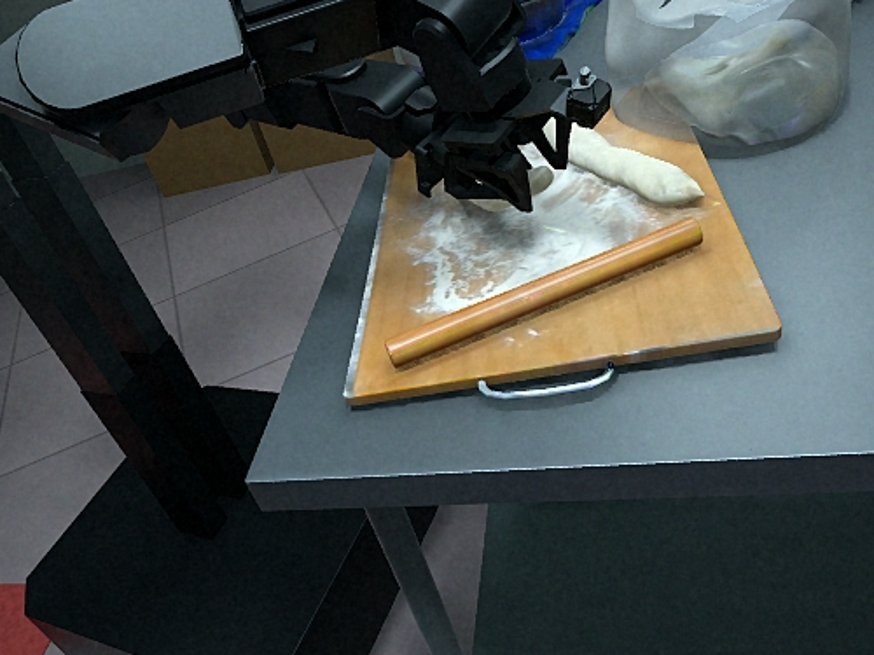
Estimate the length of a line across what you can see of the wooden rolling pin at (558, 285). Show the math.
Physical span ≈ 28.4 cm
Endpoints: (388, 355), (700, 228)
Span in pixels = √((700 − 388)² + (355 − 228)²) = 337 px
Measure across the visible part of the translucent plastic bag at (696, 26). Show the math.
Physical span ≈ 23.9 cm
Endpoints: (606, 26), (850, 26)
Span in pixels = 850 − 606 = 244 px
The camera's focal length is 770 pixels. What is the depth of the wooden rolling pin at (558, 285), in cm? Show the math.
Distance from the camera = focal length × physical span / span in pixels = 770 × 28.4 / 337 = 64.9 cm
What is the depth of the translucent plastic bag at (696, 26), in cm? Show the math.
Distance from the camera = focal length × physical span / span in pixels = 770 × 23.9 / 244 = 75.4 cm
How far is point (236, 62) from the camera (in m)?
0.57
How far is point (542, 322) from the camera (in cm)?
65.7
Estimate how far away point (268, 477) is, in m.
0.65
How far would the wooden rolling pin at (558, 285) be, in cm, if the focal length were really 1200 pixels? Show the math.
Distance from the camera = focal length × physical span / span in pixels = 1200 × 28.4 / 337 = 101.1 cm
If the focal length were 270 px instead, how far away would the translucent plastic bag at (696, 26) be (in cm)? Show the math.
Distance from the camera = focal length × physical span / span in pixels = 270 × 23.9 / 244 = 26.4 cm
